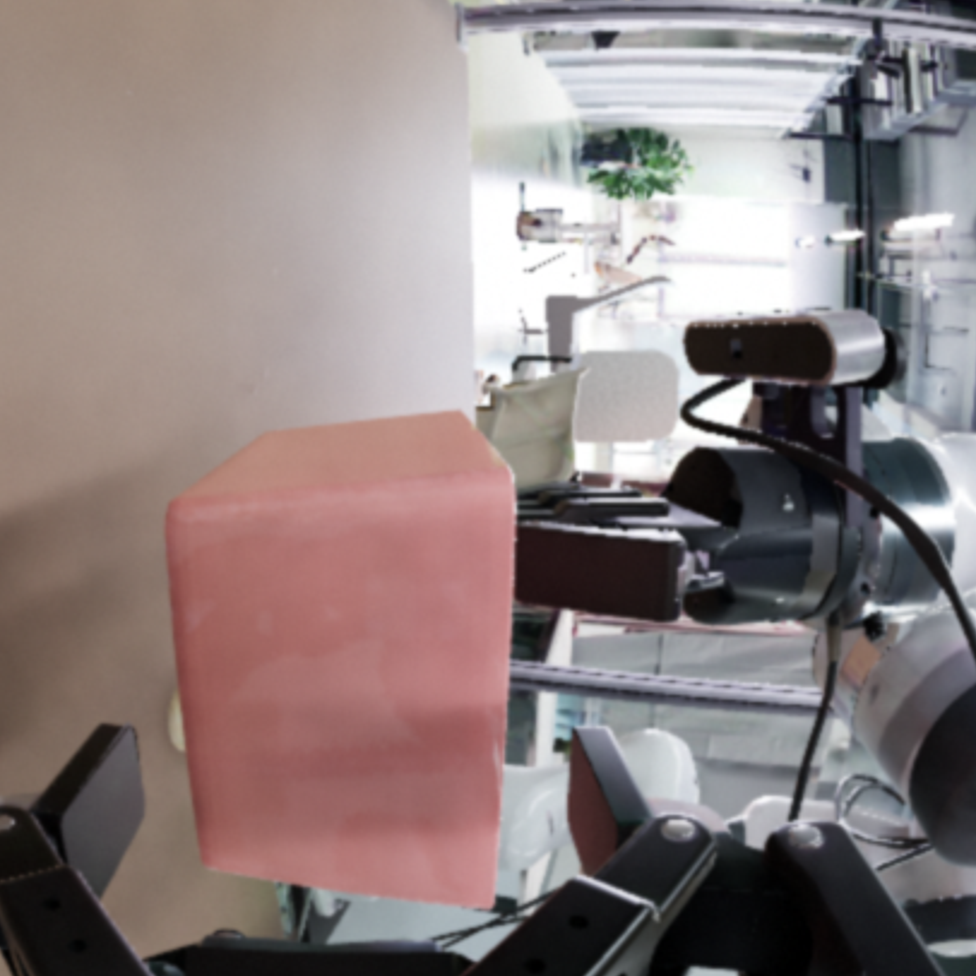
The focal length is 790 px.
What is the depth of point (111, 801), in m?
0.13
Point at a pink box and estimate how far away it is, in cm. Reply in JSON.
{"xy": [364, 590], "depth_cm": 15.5}
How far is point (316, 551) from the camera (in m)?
0.15
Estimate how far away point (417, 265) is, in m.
1.04
